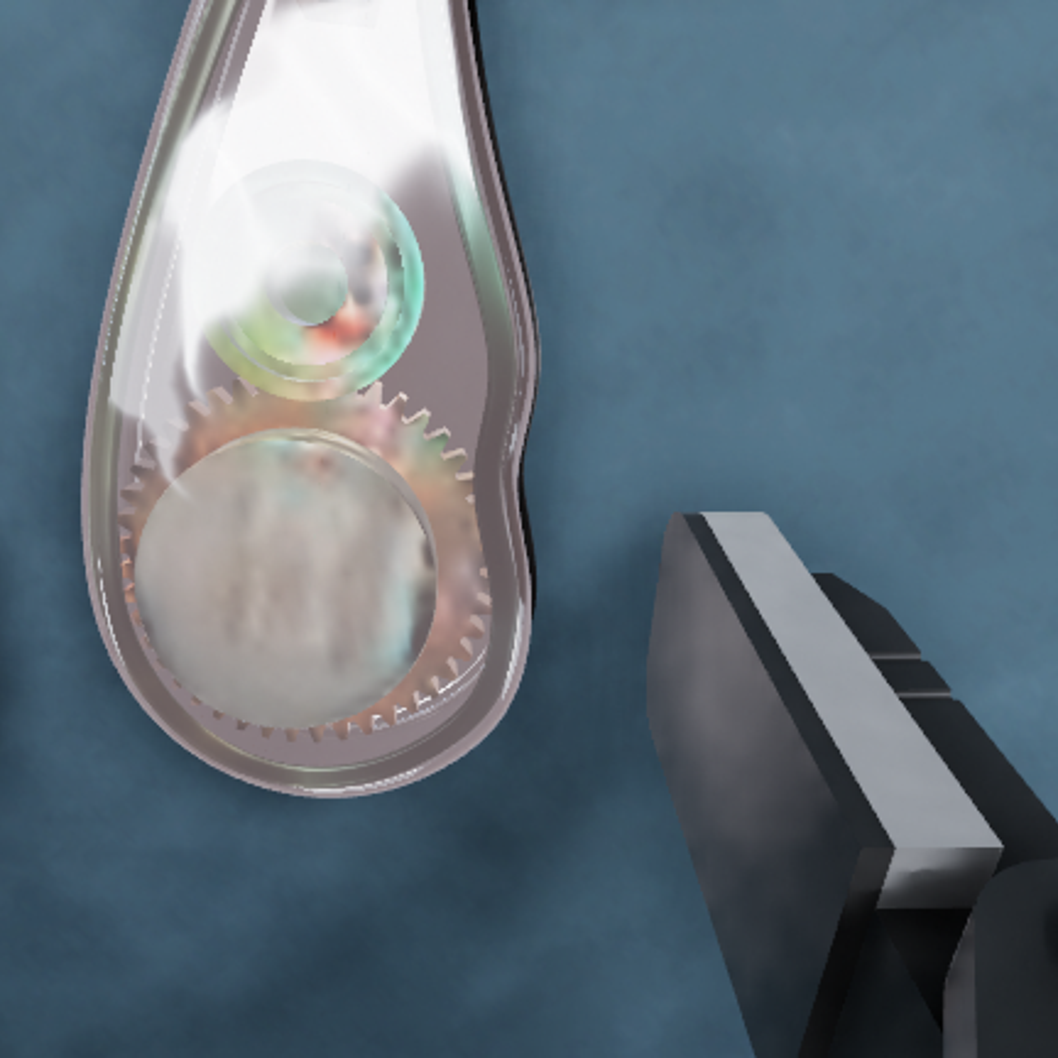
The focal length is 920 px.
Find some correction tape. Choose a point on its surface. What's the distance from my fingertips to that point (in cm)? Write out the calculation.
Where the fingertips would meet: pixel (302, 618), depth ≈ 7.9 cm
Correction tape: pixel (331, 491), depth ≈ 7.7 cm
Forward = object depth − fingertip depth = 7.7 − 7.9 = -0.2 cm
Right of the fingertips ≈ 0.3 cm
Down from the fingertips ≈ -1.1 cm
Total distance = √(forward² + right² + down²) = √((-0.2)² + 0.3² + (-1.1)²) = 1.2 cm
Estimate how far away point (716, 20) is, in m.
0.082
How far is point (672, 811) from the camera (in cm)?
10.1
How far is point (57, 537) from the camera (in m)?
0.094
